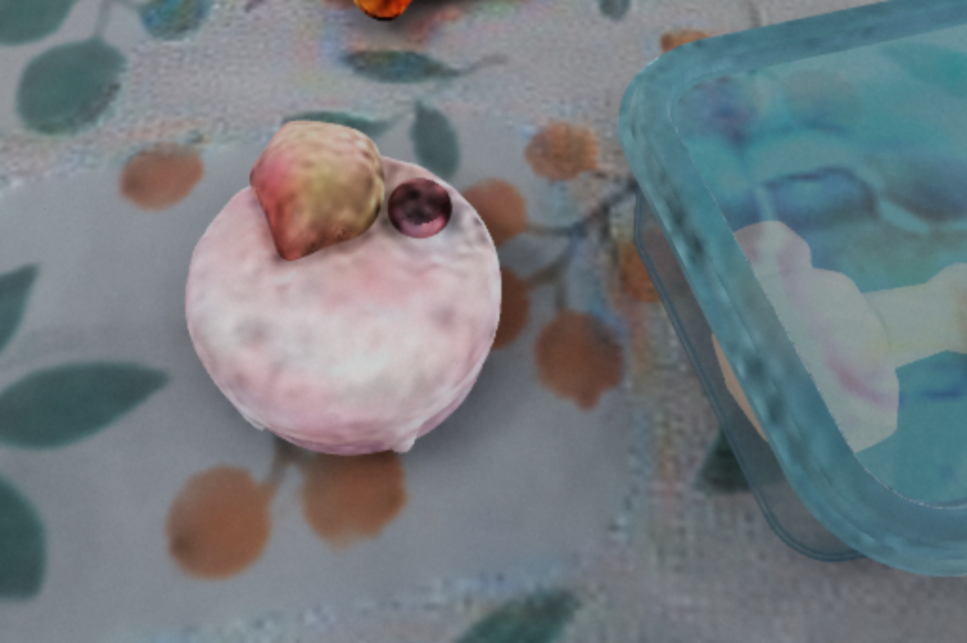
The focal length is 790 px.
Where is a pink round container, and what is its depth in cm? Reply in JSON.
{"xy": [394, 271], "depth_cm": 15.9}
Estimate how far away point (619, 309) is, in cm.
19.1
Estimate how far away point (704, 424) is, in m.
0.177
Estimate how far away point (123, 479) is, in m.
0.172
